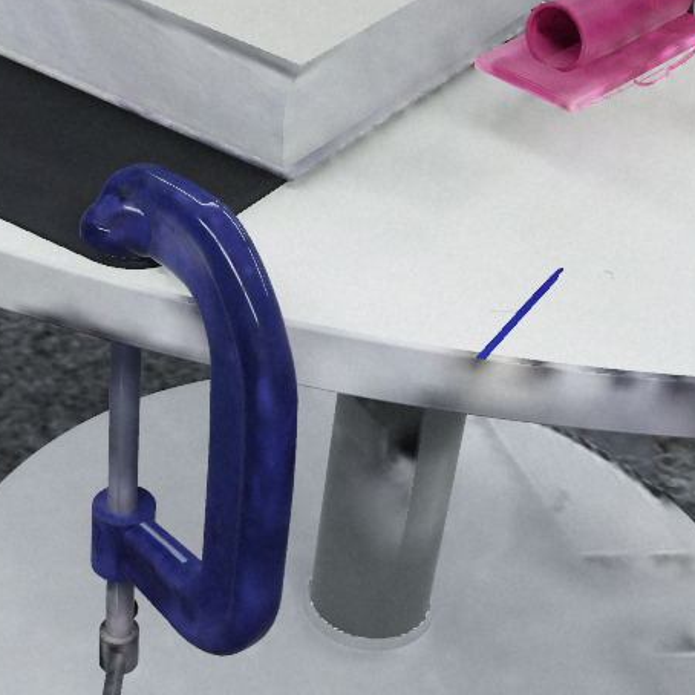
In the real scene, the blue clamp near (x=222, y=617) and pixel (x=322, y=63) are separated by 198 mm, point to point.
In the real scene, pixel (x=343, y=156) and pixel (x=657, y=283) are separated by 128 mm, point to point.
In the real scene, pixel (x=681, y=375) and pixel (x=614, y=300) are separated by 44 mm, point to point.
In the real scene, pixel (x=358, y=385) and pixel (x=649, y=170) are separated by 171 mm, point to point.
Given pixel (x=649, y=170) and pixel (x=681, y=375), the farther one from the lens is pixel (x=649, y=170).
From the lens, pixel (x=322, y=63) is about 614 mm away.
